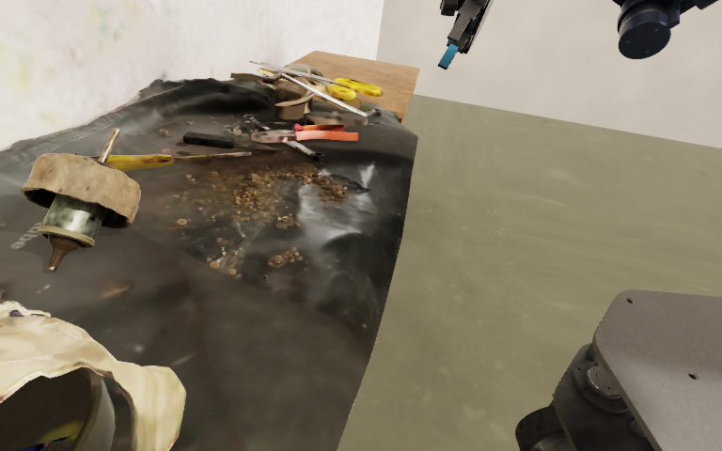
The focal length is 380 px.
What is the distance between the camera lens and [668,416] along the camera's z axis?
454 millimetres

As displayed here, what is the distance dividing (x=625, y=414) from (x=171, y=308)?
2.287ft

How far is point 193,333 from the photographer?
0.30 m

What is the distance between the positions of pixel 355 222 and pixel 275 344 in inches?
7.70

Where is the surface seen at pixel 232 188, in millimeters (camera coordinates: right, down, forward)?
(-166, -48, 487)

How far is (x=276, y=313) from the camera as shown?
0.33m

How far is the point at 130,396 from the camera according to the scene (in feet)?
0.62

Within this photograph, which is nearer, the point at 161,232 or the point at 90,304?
the point at 90,304

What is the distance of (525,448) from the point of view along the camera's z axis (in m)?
0.72

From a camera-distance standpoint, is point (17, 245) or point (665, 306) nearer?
point (17, 245)

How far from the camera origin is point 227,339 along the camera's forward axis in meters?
0.30

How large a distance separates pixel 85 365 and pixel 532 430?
77.1cm

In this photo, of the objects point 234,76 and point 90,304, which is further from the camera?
point 234,76

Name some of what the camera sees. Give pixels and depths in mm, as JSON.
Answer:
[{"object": "orange handled pliers", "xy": [293, 135], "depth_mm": 620}, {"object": "round brown cap", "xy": [94, 183], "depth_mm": 325}, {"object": "crumpled beige cloth", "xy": [38, 335], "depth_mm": 188}]

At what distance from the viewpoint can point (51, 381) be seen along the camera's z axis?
201 millimetres

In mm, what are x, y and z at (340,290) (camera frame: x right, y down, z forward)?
(-19, 62, 356)

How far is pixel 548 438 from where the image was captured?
2.358 feet

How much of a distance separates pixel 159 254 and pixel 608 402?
699mm
